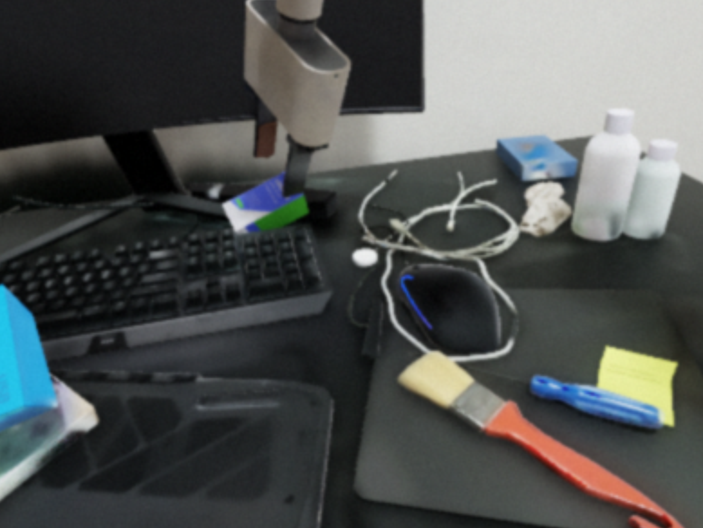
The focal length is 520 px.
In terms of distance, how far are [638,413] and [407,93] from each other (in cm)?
42.0

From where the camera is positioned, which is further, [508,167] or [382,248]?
[508,167]

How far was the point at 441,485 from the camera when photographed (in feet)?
1.145

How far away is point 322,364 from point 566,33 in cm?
71.5

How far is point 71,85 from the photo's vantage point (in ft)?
1.990

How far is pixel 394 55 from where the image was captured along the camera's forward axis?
1.995 feet

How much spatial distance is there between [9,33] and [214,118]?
9.64 inches

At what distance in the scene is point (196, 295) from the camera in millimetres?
501

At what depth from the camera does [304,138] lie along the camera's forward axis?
50.4cm

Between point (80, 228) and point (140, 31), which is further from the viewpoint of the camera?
point (80, 228)

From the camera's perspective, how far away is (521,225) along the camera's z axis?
643 mm

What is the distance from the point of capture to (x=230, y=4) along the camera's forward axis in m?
0.591

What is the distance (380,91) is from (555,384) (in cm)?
39.6

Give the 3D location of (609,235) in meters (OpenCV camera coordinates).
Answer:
(0.285, -0.032, 0.596)

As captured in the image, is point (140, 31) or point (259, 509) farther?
point (140, 31)

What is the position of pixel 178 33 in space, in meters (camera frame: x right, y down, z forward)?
(-0.209, -0.276, 0.601)

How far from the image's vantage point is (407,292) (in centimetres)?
49.3
